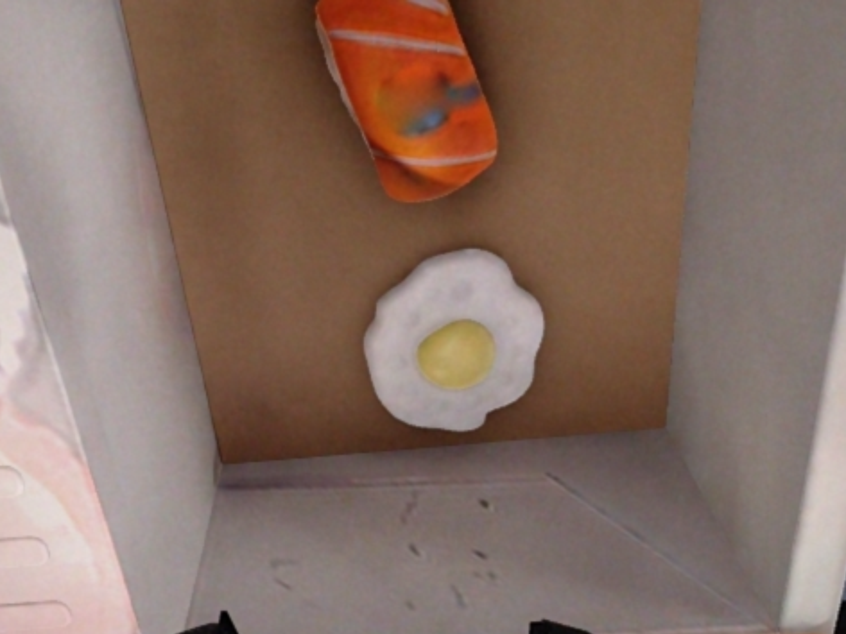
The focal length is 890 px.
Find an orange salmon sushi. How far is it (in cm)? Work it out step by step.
Location: (407, 137)
Edges: (348, 110), (471, 64)
Size in pixels = √((471 − 348)² + (110 − 64)²) = 131 px
Physical size ≈ 3.3 cm
Distance = focal length × physical size ÷ size in pixels = 890 × 3.3 ÷ 131 = 22.4 cm
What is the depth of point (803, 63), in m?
0.175
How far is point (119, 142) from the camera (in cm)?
21.6
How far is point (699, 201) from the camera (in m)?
0.241
